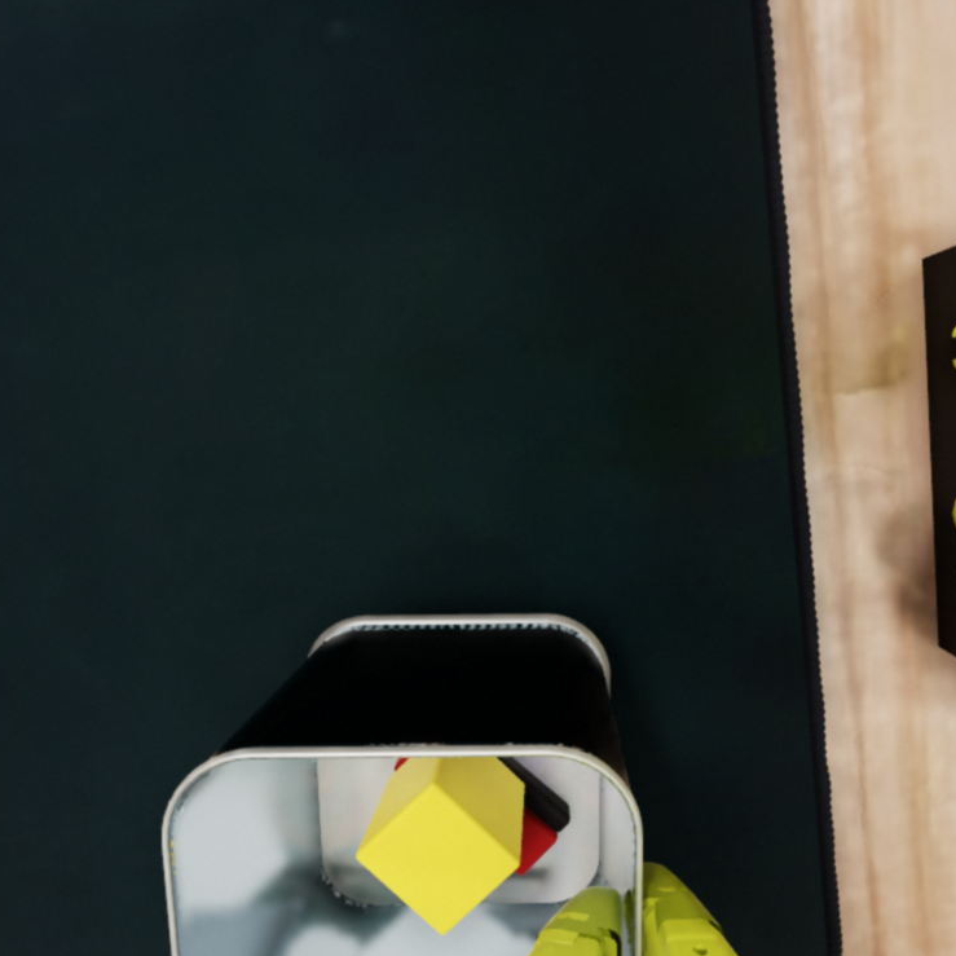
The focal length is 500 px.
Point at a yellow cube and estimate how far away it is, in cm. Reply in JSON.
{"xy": [439, 864], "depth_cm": 7.9}
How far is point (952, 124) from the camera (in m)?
0.119
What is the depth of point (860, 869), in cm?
13.9
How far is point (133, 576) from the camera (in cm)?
12.7
